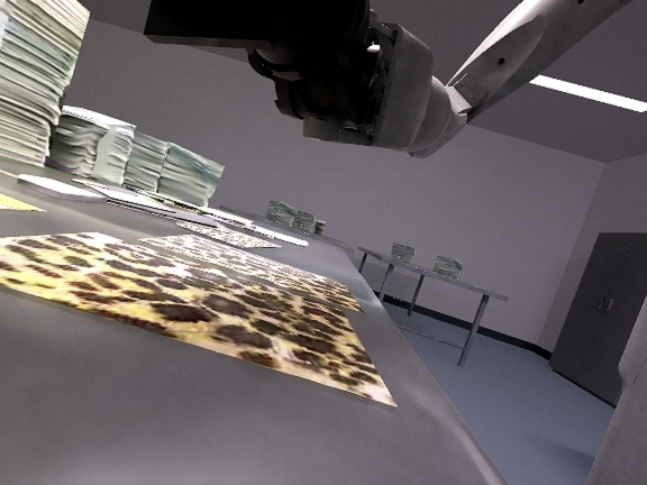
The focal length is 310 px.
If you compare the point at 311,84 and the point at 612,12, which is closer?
the point at 311,84

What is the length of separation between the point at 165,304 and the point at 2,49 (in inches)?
27.13

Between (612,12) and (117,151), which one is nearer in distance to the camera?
(612,12)

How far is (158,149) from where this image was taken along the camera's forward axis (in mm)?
1043

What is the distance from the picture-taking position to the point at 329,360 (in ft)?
0.44

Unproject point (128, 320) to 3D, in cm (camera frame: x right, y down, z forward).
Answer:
(-7.2, 2.9, 10.6)

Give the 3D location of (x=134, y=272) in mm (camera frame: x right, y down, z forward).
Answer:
(-104, 17, 159)

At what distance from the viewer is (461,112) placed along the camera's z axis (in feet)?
1.86

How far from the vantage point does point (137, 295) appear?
130 millimetres

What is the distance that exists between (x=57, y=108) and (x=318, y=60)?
717 millimetres

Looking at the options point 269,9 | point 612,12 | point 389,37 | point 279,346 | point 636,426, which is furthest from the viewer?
point 612,12

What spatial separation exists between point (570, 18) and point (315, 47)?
1.818 ft

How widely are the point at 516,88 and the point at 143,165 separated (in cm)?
106.6

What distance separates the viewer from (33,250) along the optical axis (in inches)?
5.43

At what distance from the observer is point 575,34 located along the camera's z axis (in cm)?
51.9

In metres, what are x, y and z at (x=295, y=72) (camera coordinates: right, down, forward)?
(-0.017, -0.096, 0.174)

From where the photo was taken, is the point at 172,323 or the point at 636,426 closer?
the point at 172,323

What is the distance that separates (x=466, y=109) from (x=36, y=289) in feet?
2.10

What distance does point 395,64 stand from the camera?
0.829 feet

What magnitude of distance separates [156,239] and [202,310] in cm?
15.7

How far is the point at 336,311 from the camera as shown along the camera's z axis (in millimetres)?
228

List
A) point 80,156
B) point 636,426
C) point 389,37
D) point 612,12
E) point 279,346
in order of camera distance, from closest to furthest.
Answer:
point 279,346
point 389,37
point 636,426
point 612,12
point 80,156

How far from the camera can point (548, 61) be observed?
0.54m
